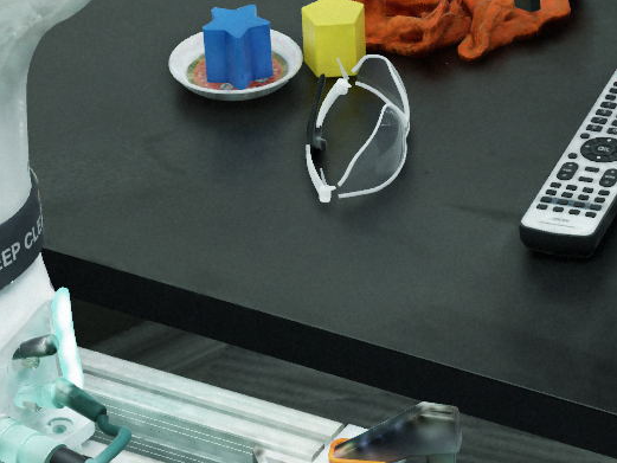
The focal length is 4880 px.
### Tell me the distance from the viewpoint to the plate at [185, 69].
About 3.17 m.

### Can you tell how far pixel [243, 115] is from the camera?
It's about 3.13 m away.

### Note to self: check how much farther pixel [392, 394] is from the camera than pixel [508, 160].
Just about 1.25 m.

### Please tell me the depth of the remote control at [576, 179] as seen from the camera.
Close to 3.00 m.

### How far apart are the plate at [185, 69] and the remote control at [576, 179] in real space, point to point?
About 0.30 m apart.

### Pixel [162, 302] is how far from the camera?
Pixel [162, 302] sits about 2.97 m away.

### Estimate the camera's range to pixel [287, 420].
It's roughly 2.82 m from the lens.

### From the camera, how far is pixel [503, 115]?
The depth is 3.11 m.

